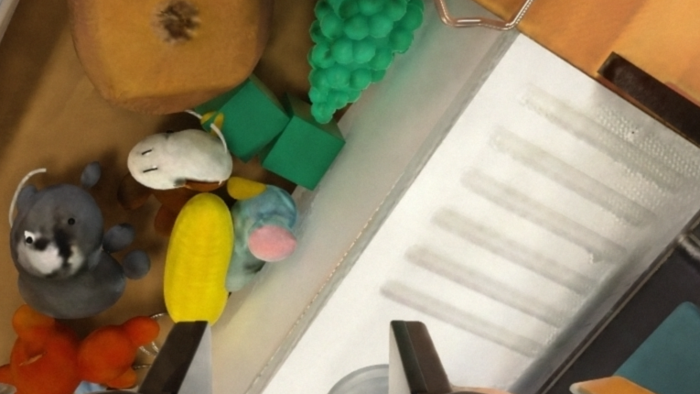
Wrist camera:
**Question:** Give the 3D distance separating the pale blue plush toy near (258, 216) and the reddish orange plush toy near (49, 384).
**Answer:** around 127 mm

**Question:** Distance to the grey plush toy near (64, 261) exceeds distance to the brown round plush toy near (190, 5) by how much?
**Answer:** around 46 mm

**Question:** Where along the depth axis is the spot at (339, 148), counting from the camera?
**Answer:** around 342 mm

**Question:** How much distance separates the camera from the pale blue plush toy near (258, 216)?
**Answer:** around 341 mm

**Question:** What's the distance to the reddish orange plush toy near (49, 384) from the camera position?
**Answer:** around 345 mm

